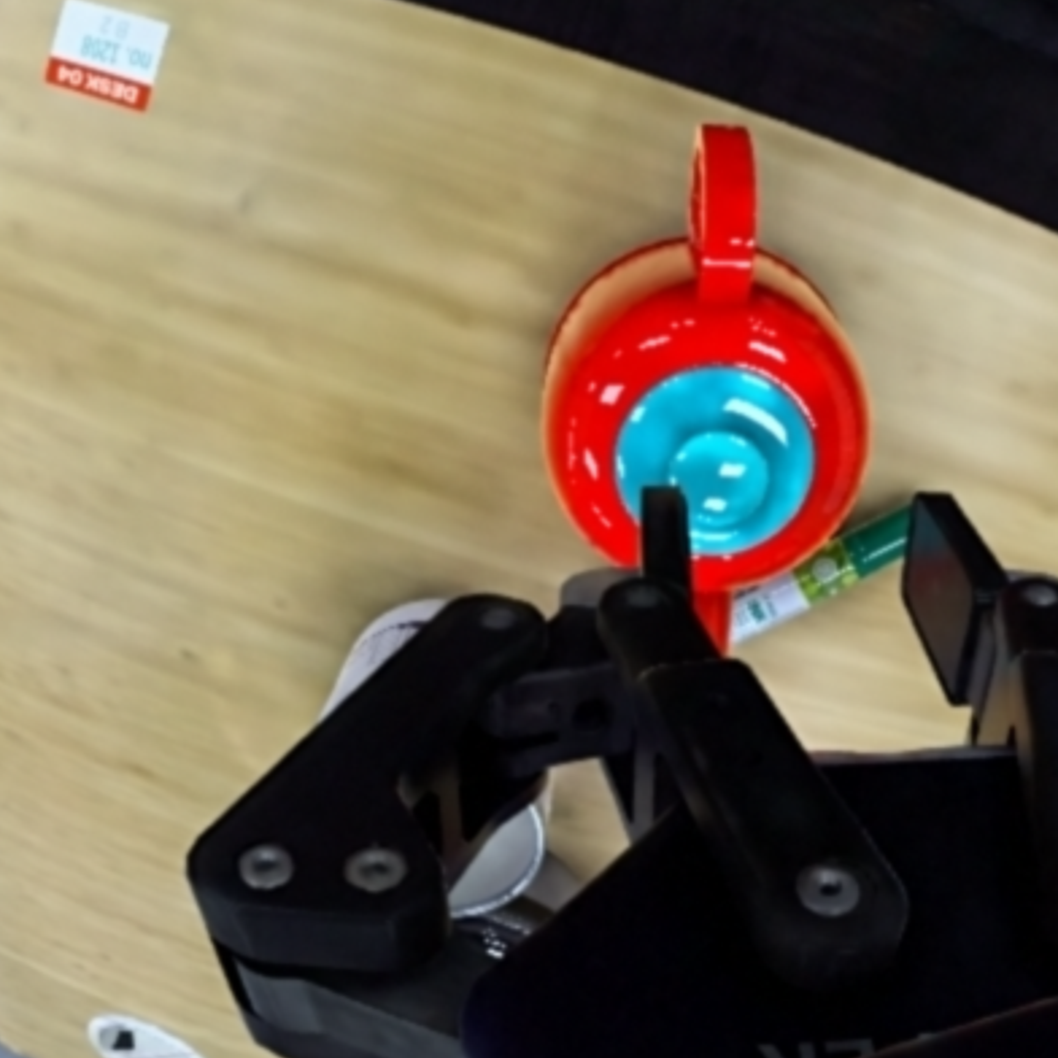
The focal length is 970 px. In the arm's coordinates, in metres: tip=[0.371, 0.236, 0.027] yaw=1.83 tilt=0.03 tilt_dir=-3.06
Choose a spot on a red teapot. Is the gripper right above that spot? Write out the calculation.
Red teapot: at (697, 295)
Going straight down, the gripper lands at: (740, 384)
Gap right in the picture ≈ -0.012 m
Gap up in the picture ≈ 0.022 m
Picture right, in the arm's axes = (cos(yaw), sin(yaw)) = (cos(1.83), sin(1.83)) = (-0.256, 0.967)
Picture up, in the arm's axes = (-sin(yaw), cos(yaw)) = (-0.967, -0.256)
Move = gap right × picture right + gap up × picture up = -0.012 × (-0.256, 0.967) + 0.022 × (-0.967, -0.256) = (-0.018, -0.017) m
Target = tip + move = (0.371, 0.236) + (-0.018, -0.017) = (0.353, 0.219) m
Distance to move = √((-0.018)² + (-0.017)²) = 0.025 m
Lined up (within 0.02 m)? 0.025 ≥ 0.02, so no
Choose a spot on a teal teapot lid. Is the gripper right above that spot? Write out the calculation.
Teal teapot lid: at (721, 427)
Going straight down, the gripper lands at: (740, 384)
Gap right in the picture ≈ -0.004 m
Gap up in the picture ≈ -0.012 m
Picture right, in the arm's axes = (cos(yaw), sin(yaw)) = (cos(1.83), sin(1.83)) = (-0.256, 0.967)
Picture up, in the arm's axes = (-sin(yaw), cos(yaw)) = (-0.967, -0.256)
Move = gap right × picture right + gap up × picture up = -0.004 × (-0.256, 0.967) + (-0.012) × (-0.967, -0.256) = (0.013, -0.001) m
Target = tip + move = (0.371, 0.236) + (0.013, -0.001) = (0.384, 0.235) m
Distance to move = √(0.013² + (-0.001)²) = 0.013 m
Lined up (within 0.02 m)? 0.013 < 0.02, so yes
